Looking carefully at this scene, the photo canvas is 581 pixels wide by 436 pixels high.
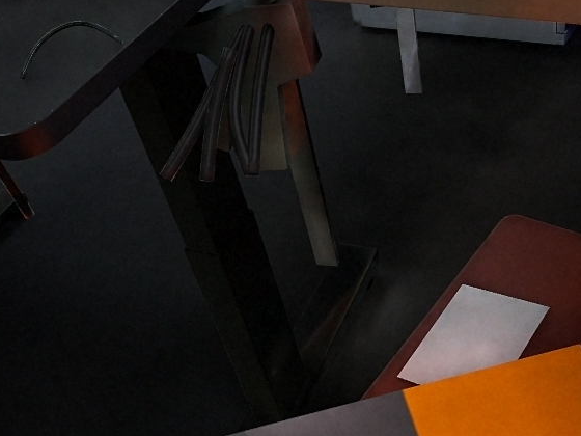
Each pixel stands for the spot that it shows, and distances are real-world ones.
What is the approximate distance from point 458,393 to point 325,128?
130.5 centimetres

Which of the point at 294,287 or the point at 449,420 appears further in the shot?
the point at 294,287

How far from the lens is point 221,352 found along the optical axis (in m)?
1.146

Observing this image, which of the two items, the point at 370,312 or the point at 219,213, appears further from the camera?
the point at 370,312

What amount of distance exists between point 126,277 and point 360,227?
0.457 metres

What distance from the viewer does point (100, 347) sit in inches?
47.67

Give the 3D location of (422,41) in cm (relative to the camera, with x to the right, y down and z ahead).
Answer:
(34.0, -45.6, 178.6)

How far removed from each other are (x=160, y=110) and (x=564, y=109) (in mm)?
1065

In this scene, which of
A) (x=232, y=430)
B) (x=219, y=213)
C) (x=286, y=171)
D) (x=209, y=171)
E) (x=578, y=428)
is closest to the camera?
(x=578, y=428)

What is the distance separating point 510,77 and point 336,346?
84.3 centimetres

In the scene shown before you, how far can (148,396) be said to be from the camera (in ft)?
3.640

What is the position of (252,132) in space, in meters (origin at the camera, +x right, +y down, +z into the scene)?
(-0.022, -0.050, 0.401)

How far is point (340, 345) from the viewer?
110.7 centimetres

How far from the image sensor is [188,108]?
0.670m

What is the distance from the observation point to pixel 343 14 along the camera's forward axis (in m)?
2.006

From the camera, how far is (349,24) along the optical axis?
194.8 cm

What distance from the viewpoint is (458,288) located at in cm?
39.8

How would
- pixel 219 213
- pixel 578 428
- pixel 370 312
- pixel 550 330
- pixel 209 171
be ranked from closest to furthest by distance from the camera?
pixel 578 428
pixel 550 330
pixel 209 171
pixel 219 213
pixel 370 312

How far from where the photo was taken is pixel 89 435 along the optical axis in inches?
42.36

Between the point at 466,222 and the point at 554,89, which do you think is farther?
the point at 554,89

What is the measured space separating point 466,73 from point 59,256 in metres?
1.001

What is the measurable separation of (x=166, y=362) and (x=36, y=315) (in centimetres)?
31.9

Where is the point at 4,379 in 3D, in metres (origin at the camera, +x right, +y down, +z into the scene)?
(-0.494, 0.278, 1.200)
